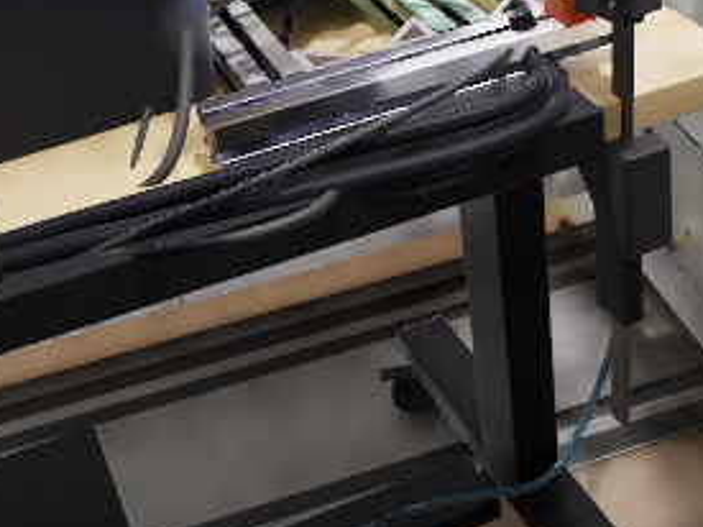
Estimate how far the surface at [640, 144] lies from the surface at [425, 88] in the physical scene.
137 millimetres.
Estimate how far from the lens the surface at [338, 464] is.
1557 millimetres.
Is the surface at [313, 280] set back farther from the camera than the surface at [640, 16]?
Yep.
Not the pixel distance, the real one: how far is the surface at [640, 16] from the surface at [313, 280]?
1190 millimetres.
